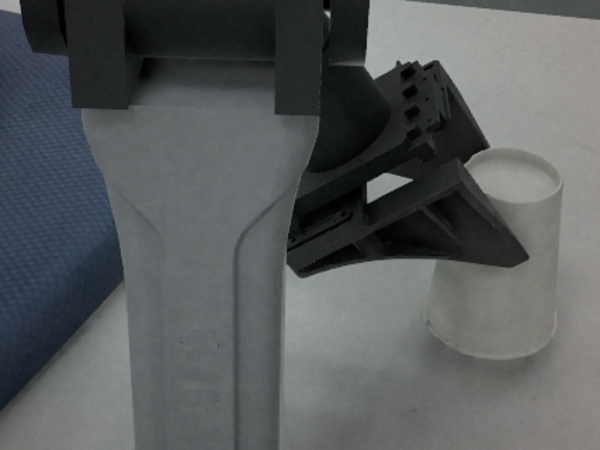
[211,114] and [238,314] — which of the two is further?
[238,314]

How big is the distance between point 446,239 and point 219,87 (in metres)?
0.331

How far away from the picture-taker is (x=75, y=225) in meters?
0.763

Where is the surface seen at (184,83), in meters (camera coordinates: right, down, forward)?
(-0.032, -0.039, 0.359)

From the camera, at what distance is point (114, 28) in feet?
1.092

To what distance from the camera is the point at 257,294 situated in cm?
38.1

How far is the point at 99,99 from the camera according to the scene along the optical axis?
0.343 meters

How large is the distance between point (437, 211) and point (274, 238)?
291 millimetres

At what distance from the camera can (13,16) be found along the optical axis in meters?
0.978

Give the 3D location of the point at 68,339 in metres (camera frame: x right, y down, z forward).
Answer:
(-0.134, 0.066, 0.749)

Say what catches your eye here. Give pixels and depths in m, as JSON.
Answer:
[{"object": "white cup", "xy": [455, 305], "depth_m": 0.711}]

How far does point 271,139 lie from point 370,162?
29.2 centimetres

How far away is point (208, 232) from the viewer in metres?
0.368

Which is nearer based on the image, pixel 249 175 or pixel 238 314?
pixel 249 175

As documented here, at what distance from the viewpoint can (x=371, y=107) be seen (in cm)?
64.8

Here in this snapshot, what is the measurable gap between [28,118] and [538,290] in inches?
14.20

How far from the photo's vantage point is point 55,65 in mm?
917

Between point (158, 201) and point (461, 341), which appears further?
point (461, 341)
